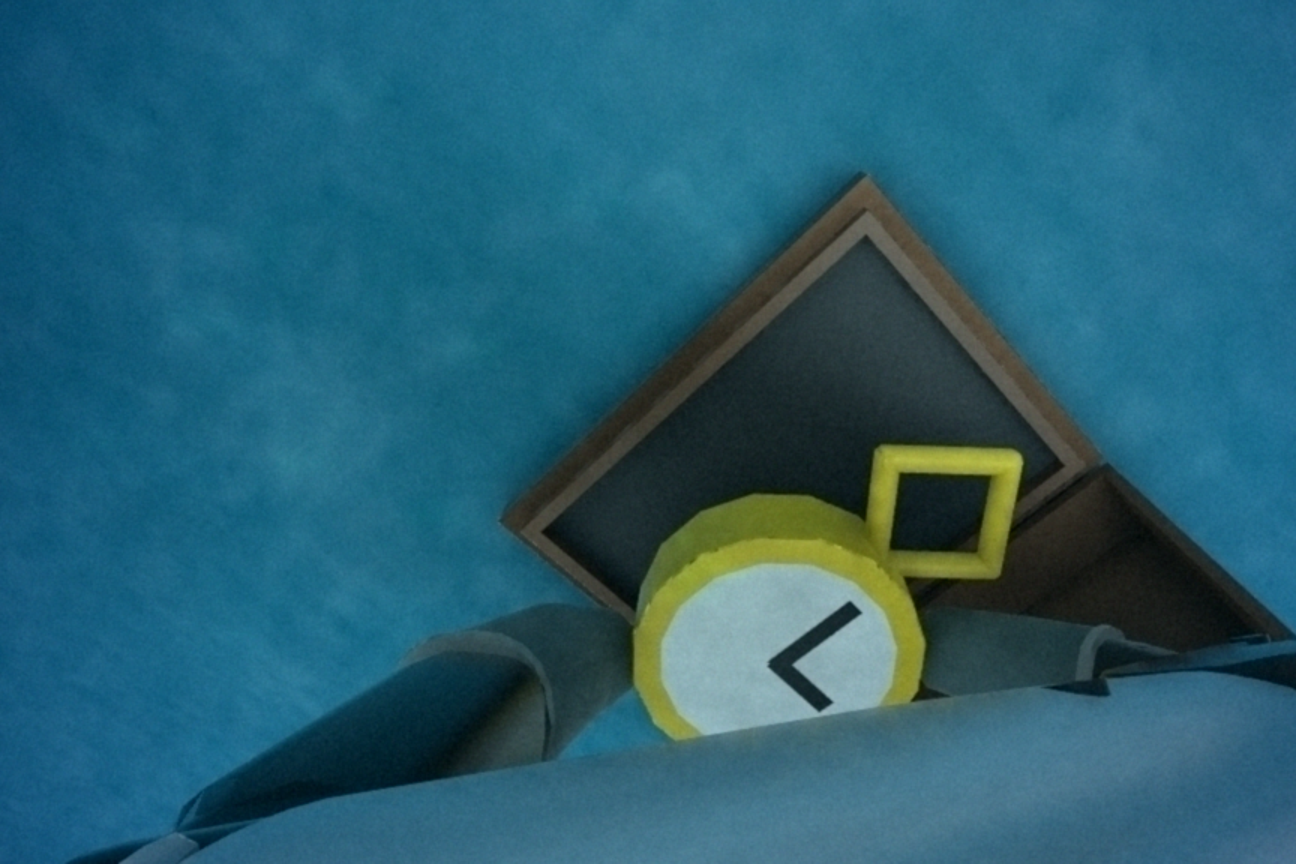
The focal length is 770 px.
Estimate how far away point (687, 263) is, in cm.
14.9
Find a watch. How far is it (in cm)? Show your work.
Pixel: (809, 594)
Edge pixels: (636, 615), (1003, 556)
Size in pixels = √((1003 - 636)² + (615 - 556)²) = 372 px
Physical size ≈ 5.8 cm
Depth = focal length × physical size / size in pixels = 770 × 5.8 / 372 = 12.0 cm
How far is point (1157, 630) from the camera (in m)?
0.15
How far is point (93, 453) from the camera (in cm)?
16.2
